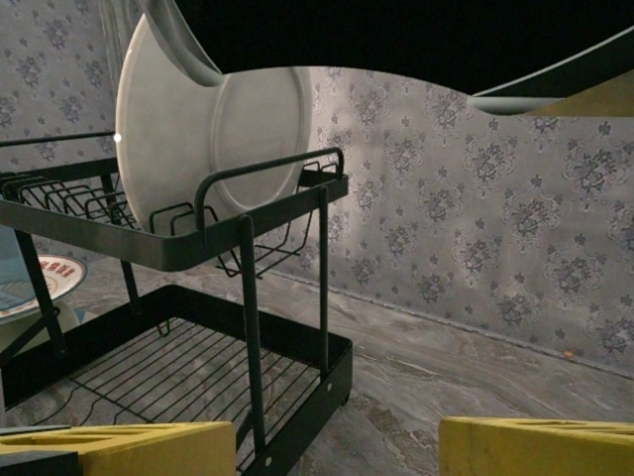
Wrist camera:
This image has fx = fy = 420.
The nearer to the camera, of the surface at 193,307 and the black dish rack @ 233,230, is the black dish rack @ 233,230.
The nearer to the camera, of the surface at 337,237 and the surface at 308,105, is the surface at 308,105.
The nearer to the camera, of the surface at 226,458 and the surface at 348,408, is the surface at 226,458.
The nearer to the camera, of the surface at 147,172 and the surface at 568,311, is the surface at 147,172.
